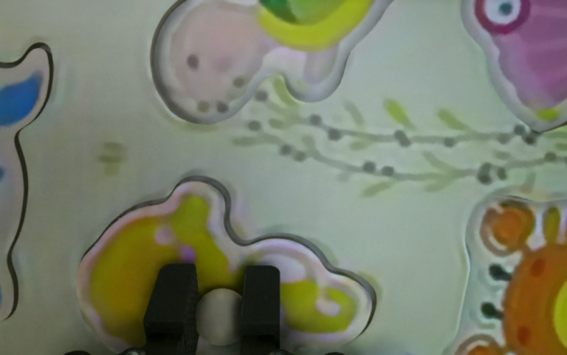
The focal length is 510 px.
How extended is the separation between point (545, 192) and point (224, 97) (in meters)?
0.08

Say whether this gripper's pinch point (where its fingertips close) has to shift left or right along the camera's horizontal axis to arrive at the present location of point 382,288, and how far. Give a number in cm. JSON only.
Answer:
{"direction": "right", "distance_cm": 3.9}

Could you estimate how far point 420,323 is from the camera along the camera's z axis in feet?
0.41

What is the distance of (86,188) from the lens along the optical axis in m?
0.12

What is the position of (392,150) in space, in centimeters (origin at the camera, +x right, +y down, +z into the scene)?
(2.6, -0.7, 12.4)

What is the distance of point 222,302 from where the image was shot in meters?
0.12

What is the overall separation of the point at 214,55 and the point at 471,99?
0.06 metres

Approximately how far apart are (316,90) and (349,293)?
5.0 centimetres

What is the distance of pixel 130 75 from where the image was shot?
12.3 centimetres

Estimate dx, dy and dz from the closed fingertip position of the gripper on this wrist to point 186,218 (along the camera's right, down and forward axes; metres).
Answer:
(-0.009, -0.018, 0.005)

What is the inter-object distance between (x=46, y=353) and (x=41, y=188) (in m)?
0.04

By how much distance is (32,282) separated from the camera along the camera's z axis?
0.13 m

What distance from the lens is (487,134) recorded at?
124mm

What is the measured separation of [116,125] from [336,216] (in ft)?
0.19

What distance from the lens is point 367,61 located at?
0.12 m

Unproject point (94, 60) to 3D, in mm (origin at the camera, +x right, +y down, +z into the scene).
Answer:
(-45, -28, 123)

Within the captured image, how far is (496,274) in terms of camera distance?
0.425 feet

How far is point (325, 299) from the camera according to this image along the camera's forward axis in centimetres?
12.5

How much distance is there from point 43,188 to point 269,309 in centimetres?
6.4

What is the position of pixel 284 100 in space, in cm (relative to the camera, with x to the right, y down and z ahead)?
(0.0, -1.9, 12.3)

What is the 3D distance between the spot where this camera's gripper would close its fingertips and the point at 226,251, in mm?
11
